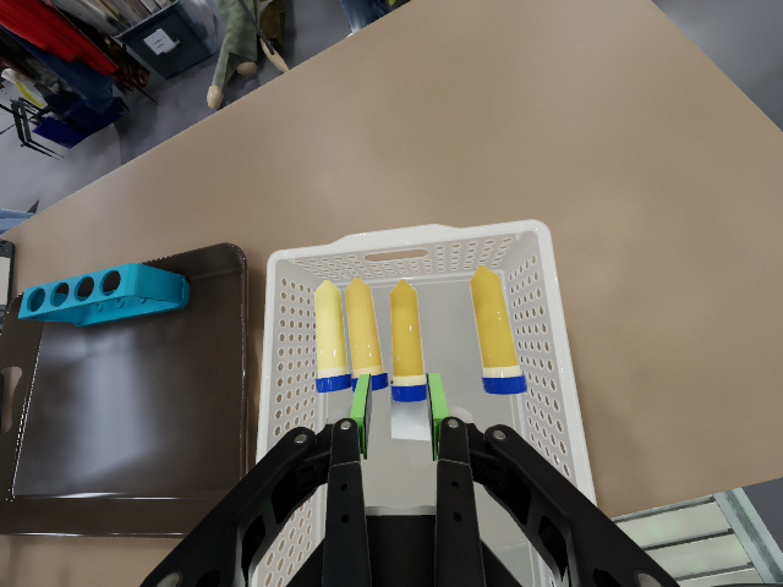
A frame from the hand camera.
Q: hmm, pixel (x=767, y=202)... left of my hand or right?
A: right
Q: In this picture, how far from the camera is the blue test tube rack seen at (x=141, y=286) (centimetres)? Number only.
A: 26.4
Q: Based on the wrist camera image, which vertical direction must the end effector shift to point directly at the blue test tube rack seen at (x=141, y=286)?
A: up
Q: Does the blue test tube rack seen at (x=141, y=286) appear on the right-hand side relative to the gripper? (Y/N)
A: N
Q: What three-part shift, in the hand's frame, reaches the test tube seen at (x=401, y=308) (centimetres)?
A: right by 0.4 / up by 2.8 / forward by 7.4
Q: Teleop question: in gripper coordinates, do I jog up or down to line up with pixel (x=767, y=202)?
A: up
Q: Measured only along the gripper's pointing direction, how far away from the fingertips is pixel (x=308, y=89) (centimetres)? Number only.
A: 26.5
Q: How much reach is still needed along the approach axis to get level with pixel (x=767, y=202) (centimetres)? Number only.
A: 8.7
